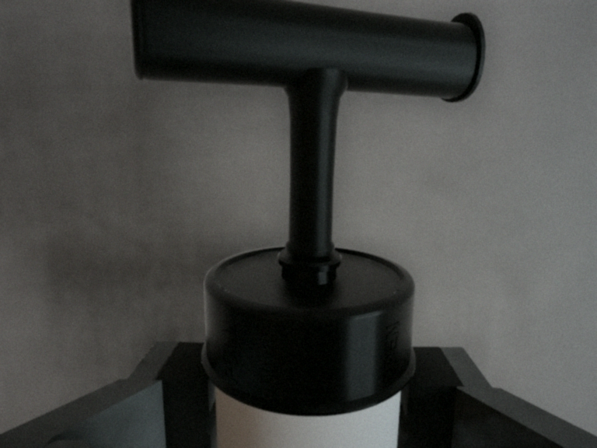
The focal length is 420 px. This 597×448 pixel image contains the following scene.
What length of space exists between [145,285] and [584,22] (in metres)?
0.125

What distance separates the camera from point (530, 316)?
112 mm

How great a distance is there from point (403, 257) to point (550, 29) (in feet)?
0.207

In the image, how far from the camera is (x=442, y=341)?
11.4 cm

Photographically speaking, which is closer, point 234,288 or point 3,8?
point 234,288

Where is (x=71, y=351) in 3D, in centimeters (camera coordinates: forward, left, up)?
(11.8, 6.3, -3.6)

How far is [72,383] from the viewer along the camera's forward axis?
0.120 meters

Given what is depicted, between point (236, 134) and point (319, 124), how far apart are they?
42 millimetres

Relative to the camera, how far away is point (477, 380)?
0.075m

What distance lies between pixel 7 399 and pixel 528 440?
132 mm

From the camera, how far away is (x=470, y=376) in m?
0.076

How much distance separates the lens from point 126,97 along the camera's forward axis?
0.339 feet

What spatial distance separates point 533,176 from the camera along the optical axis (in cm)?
10.5

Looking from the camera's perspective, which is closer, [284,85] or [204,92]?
[284,85]

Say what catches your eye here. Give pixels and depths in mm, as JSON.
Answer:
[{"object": "white air pump", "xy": [340, 325], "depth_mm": 59}]

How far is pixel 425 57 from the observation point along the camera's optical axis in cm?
7.1

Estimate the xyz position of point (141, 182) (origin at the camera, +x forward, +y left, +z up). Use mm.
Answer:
(108, 40, 11)

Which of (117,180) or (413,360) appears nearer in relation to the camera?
(413,360)
